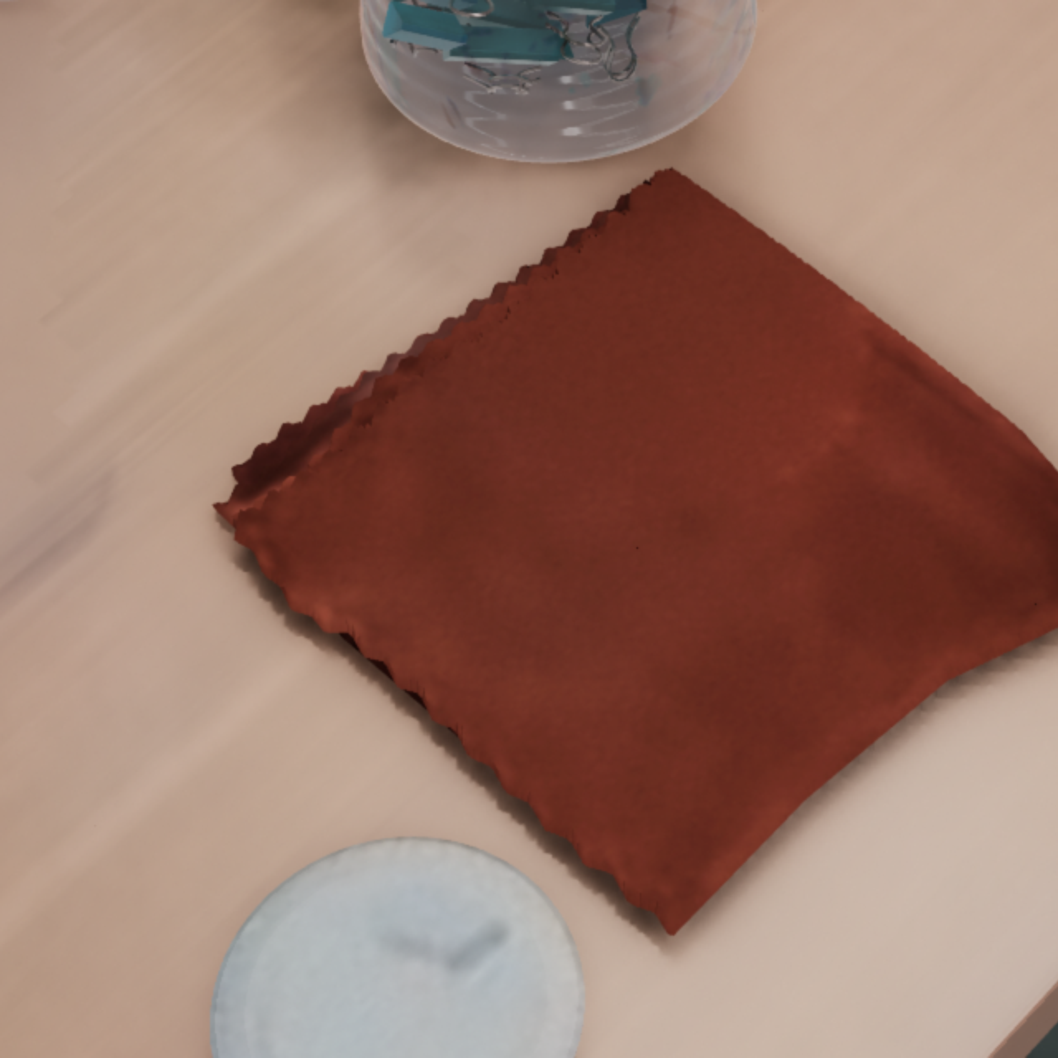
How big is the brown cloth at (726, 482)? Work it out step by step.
True span ≈ 14.6 cm
Endpoints: (430, 717), (907, 340)
Span in pixels = √((907 - 430)² + (717 - 340)²) = 608 px
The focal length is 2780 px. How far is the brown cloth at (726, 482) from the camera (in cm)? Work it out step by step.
Distance from the camera = focal length × true span / span in pixels = 2780 × 14.6 / 608 = 66.8 cm
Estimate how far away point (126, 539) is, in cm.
65.0
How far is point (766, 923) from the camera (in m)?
0.592
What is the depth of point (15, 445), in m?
0.665
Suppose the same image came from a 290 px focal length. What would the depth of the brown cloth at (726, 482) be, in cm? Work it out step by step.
Distance from the camera = focal length × true span / span in pixels = 290 × 14.6 / 608 = 7.0 cm
